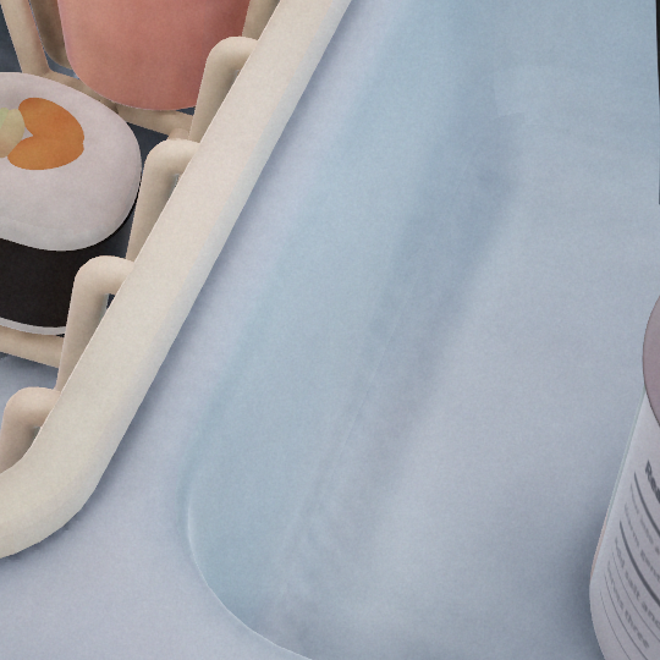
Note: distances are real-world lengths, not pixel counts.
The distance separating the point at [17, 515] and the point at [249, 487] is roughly 2.1 inches.
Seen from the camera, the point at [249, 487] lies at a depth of 11.7 inches.
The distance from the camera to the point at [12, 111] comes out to 12.8 inches.
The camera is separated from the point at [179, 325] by 11.0 inches.
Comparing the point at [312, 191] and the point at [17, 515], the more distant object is the point at [312, 191].
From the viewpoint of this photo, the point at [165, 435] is 10.7 inches away.
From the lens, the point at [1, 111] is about 12.8 inches away.
